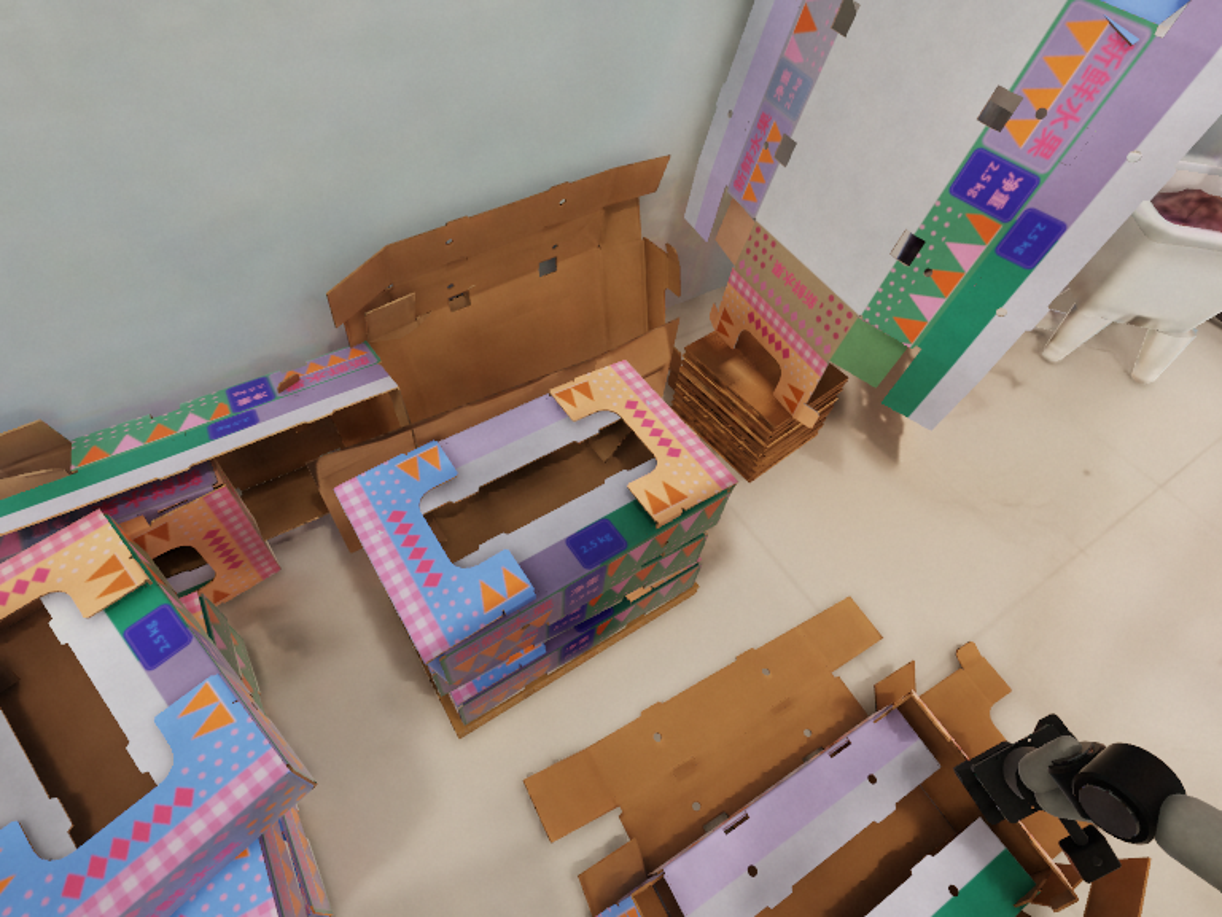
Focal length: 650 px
Question: How far into the scene is the fruit box seen at (630, 607), counting from the camera?
[1] 36 in
[2] 24 in
Answer: 1

Question: What's the real length of the colourful box seen at (530, 476), longest dimension?
[1] 30 in
[2] 5 in
[3] 16 in
[4] 9 in
Answer: 3

Question: Planning a pinch grasp on the colourful box seen at (530, 476): how wide is it?
[1] 10 in
[2] 5 in
Answer: 1

